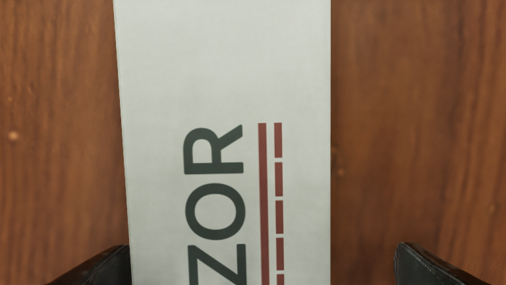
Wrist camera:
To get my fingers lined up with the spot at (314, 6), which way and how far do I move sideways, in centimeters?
right by 1.3 centimeters
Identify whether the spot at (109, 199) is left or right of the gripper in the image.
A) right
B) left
B
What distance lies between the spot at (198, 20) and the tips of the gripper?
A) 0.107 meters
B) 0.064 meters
B
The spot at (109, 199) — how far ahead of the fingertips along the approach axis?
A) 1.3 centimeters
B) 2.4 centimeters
B
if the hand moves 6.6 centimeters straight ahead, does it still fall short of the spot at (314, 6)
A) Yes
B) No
B
